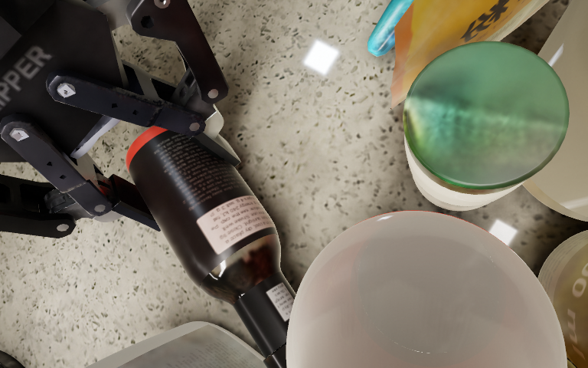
Operator: What's the depth to the small dark sauce bottle at <247, 270> in millimeters? Answer in JSON.
Robot: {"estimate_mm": 196}
Operator: Now find how far the small dark sauce bottle at <247, 270> is from the spot at <130, 257>. [millimeters] Answer in JSON.
Robot: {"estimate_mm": 128}
Operator: Let me know the depth of the spot at <342, 191>. [millimeters] Answer in JSON.
Robot: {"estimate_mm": 241}
Operator: quick check: the spot at <158, 208> or the spot at <174, 71> closer to cam? Answer in JSON.
Robot: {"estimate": "spot at <158, 208>"}
Operator: Depth estimate for the spot at <214, 82>, please. [millimeters] Answer in JSON.
Robot: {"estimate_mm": 183}
Operator: Of the two, the spot at <130, 257> and the spot at <60, 225>, which one is farther back? Answer in JSON.
Robot: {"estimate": "spot at <130, 257>"}
